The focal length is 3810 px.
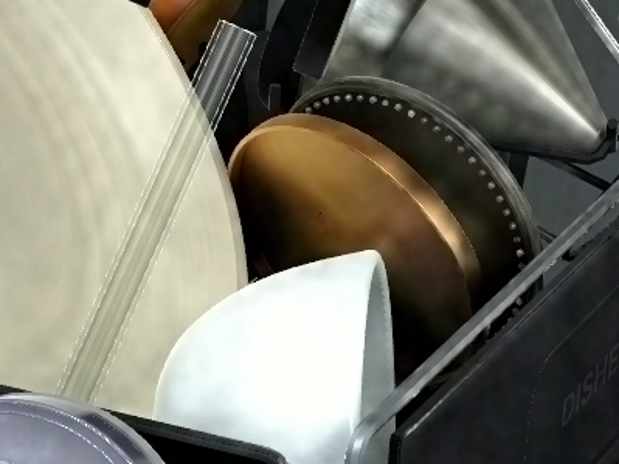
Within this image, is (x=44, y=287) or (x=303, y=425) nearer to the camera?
(x=303, y=425)

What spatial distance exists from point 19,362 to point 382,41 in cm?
16.8

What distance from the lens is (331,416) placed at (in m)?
0.912

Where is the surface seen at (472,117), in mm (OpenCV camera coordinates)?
(48, -34, 1123)

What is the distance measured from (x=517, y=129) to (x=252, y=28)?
20.9cm

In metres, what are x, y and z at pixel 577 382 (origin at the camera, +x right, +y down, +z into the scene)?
(0.075, 0.042, 1.066)

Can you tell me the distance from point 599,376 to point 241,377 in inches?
7.39

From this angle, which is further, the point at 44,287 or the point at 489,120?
the point at 489,120

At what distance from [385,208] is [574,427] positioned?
8.3cm

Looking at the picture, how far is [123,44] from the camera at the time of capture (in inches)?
43.55

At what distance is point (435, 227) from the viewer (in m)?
1.038

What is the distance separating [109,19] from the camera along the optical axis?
110.7 cm

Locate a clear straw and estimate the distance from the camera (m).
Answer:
(231, 42), 0.897 m

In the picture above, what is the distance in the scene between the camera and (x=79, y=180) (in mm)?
1083

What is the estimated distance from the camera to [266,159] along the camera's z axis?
1.083 metres

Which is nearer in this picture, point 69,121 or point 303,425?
point 303,425

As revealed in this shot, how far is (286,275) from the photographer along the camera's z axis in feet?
3.131

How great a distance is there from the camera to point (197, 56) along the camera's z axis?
4.047 ft
